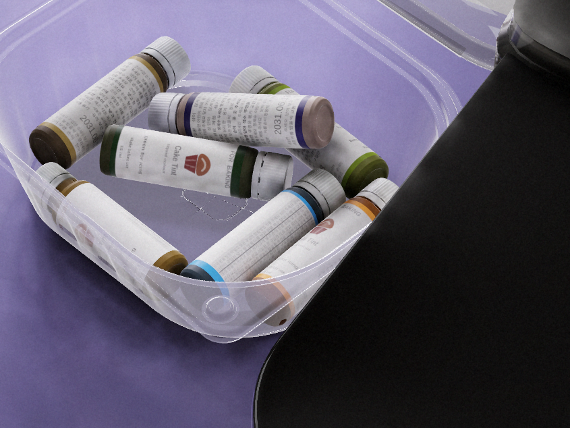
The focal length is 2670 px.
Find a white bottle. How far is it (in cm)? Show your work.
Position in the image: (129, 87)
Endpoints: (37, 159), (161, 66)
Size in pixels = √((161 − 37)² + (159 − 66)²) = 155 px
True size ≈ 6.8 cm
Depth = focal length × true size / size in pixels = 2670 × 6.8 / 155 = 117.1 cm
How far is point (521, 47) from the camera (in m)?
0.763
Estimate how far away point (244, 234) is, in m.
1.077
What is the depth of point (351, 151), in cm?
110.6
